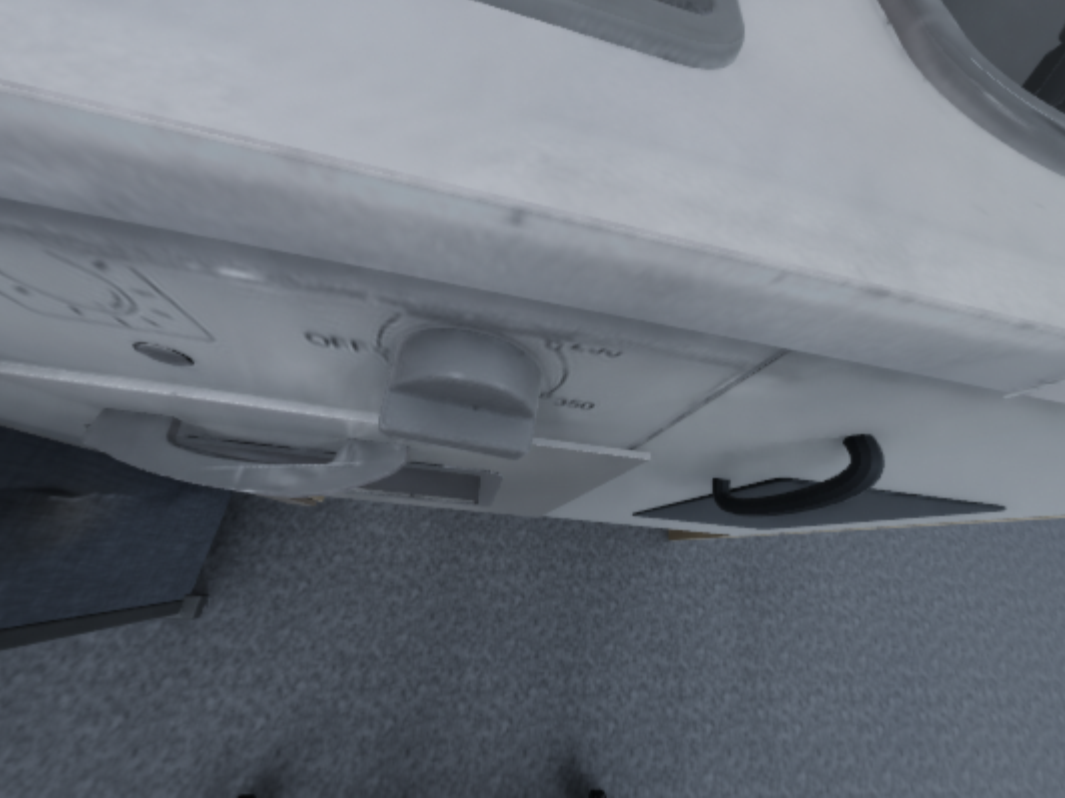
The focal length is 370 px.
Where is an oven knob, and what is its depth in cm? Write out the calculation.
Position in the image: (437, 367)
Opposite edges: (388, 377), (538, 403)
Size in the image = √((538 − 388)² + (403 − 377)²) = 152 px
True size ≈ 3.6 cm
Distance = focal length × true size ÷ size in the image = 370 × 3.6 ÷ 152 = 8.8 cm
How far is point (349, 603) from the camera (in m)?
0.551
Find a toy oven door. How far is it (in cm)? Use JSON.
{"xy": [109, 421], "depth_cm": 15.6}
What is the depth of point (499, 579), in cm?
60.3
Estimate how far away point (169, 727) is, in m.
0.466
